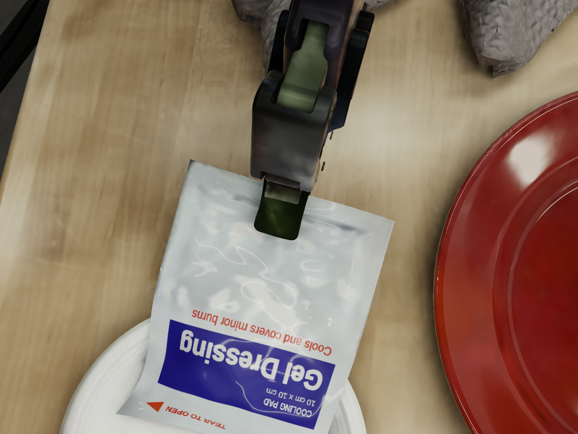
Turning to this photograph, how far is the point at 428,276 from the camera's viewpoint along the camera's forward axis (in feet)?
1.216

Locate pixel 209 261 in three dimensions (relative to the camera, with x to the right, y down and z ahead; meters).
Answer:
(-0.041, 0.023, 0.329)

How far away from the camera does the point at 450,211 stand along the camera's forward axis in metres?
0.353

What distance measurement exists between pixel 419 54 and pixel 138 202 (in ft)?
0.637

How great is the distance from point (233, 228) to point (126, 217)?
0.269 feet

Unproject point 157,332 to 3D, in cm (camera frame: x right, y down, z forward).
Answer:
(-6.8, 5.9, 33.3)

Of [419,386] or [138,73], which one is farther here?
[138,73]

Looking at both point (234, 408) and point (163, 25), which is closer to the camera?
point (234, 408)

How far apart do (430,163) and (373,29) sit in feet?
0.305

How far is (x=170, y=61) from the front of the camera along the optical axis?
1.309 feet

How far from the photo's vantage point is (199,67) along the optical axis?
0.398m

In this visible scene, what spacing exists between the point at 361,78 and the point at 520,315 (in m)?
0.168

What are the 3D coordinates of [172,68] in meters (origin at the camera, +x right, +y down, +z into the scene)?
(-0.072, -0.092, 0.398)

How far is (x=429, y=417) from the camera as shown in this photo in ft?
1.159

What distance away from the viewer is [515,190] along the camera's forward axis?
0.363 m

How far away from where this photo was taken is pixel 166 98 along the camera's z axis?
39.4cm

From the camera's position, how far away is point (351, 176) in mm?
384

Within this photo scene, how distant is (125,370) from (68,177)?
0.399 feet

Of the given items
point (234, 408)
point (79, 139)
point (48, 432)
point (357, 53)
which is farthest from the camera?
point (79, 139)

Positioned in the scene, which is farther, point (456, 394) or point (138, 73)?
point (138, 73)

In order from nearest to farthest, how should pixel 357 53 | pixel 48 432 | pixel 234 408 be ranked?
pixel 357 53 < pixel 234 408 < pixel 48 432

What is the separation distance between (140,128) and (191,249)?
10.0 cm

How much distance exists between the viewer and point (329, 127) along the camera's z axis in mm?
269
